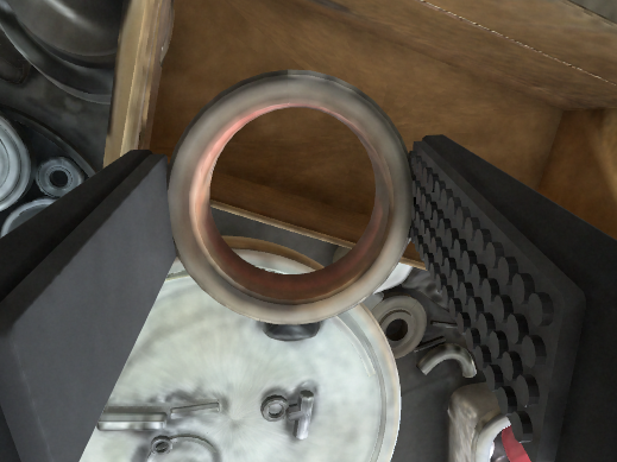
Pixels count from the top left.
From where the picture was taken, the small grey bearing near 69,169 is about 22.3 cm away.
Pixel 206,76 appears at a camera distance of 23.1 cm.
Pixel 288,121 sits 24.4 cm from the camera.
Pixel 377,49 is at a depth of 24.5 cm.
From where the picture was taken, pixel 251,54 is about 23.3 cm away.
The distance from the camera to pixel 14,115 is 21.4 cm.
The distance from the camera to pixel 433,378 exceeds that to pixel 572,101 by 5.0 cm.
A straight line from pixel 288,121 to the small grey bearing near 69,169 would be 9.8 cm long.
